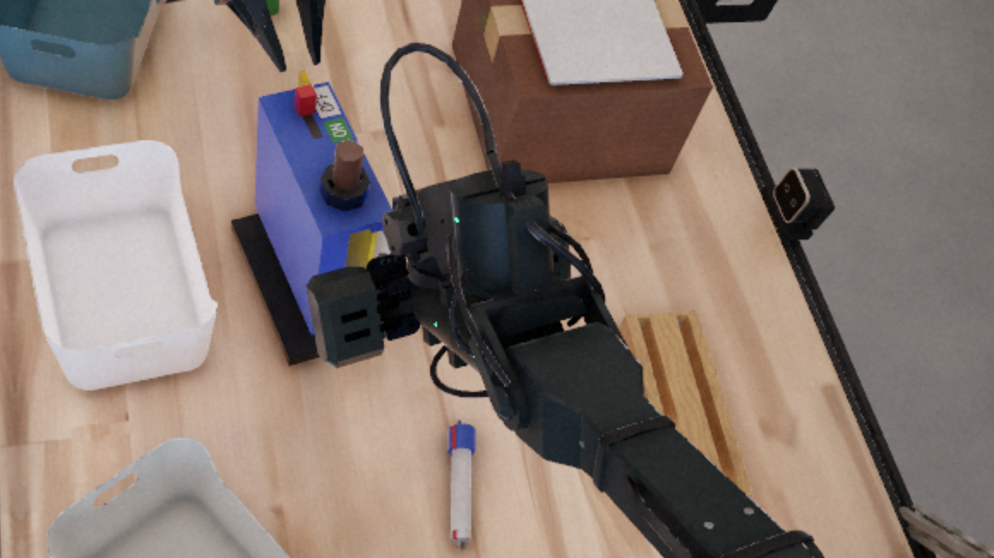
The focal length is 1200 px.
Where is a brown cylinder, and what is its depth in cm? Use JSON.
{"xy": [352, 170], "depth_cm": 85.7}
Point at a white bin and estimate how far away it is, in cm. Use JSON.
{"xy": [113, 237], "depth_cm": 104.5}
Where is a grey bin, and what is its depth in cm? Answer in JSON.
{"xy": [148, 545], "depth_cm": 91.0}
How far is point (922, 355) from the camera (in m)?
2.226
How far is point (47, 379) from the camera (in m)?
0.969
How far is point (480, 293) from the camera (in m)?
0.698
